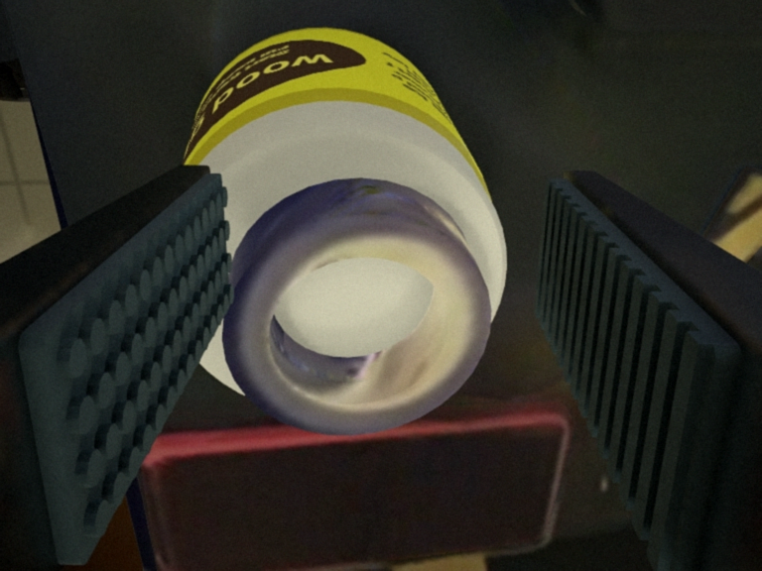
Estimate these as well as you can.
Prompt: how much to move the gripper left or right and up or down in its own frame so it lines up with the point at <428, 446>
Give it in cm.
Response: Right: 1.5 cm, down: 12.5 cm

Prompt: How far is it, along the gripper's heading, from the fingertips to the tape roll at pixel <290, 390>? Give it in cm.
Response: About 2.3 cm

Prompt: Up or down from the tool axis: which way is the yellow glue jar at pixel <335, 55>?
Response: Up

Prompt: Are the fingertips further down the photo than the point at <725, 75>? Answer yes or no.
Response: Yes

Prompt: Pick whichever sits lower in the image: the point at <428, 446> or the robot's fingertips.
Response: The point at <428, 446>

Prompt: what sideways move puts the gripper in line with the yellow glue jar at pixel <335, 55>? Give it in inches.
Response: Left: 0.5 in

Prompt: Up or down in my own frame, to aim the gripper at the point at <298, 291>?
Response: Down

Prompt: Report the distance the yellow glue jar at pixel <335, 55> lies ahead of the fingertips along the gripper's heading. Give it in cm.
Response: About 7.4 cm

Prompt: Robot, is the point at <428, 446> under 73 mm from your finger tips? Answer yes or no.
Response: No

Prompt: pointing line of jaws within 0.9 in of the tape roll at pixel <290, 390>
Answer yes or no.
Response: No

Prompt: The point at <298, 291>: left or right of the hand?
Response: Left

